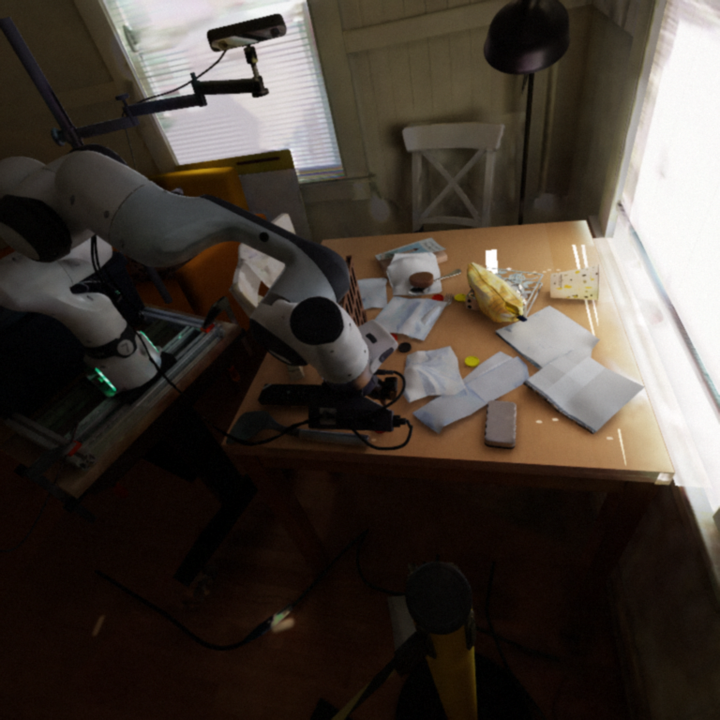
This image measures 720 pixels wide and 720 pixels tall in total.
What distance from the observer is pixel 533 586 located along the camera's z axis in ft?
4.32

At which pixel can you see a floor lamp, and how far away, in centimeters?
[508, 42], 102.6 centimeters

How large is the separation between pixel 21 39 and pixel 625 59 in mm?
1523

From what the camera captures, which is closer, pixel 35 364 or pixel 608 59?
pixel 35 364

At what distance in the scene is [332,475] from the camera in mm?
1730

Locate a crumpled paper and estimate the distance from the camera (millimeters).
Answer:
(442,363), 1017 millimeters

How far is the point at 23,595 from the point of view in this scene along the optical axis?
5.259ft

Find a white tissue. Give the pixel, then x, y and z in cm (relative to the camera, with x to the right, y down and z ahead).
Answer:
[399, 265], at (11.8, -27.9, 127.9)

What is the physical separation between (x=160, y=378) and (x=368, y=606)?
94.1 centimetres

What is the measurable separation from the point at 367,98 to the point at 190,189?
93.6 centimetres

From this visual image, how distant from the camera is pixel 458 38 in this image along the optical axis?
5.357 feet

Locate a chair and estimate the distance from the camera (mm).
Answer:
(421, 141), 1839 mm

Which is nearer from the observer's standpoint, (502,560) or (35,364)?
(35,364)

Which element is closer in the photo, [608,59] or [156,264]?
[156,264]

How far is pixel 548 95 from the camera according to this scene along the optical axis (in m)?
1.70

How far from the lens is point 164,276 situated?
220.6 cm

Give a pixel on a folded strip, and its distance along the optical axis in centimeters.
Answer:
(448,412), 89.9 centimeters

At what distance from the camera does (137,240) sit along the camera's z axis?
0.59 meters

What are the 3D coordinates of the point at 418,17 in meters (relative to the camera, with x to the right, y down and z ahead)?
(0.217, -1.270, 1.601)

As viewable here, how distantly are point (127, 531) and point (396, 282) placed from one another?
4.734 ft

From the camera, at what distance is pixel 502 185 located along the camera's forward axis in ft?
6.50

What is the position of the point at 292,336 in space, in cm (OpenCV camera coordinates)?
(-8.7, -3.1, 56.1)

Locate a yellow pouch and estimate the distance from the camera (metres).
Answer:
[494,293], 1.062 metres
